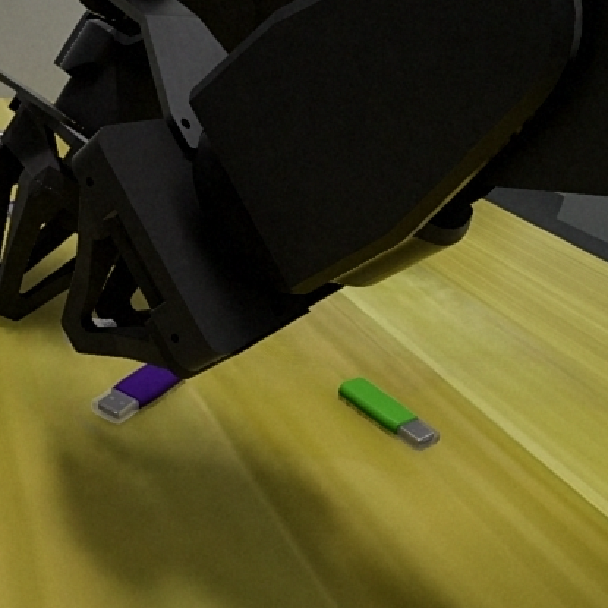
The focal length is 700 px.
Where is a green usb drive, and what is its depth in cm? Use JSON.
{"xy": [352, 393], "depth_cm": 34.9}
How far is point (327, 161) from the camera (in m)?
0.153
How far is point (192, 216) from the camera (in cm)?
18.6
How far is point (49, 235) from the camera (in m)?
0.396
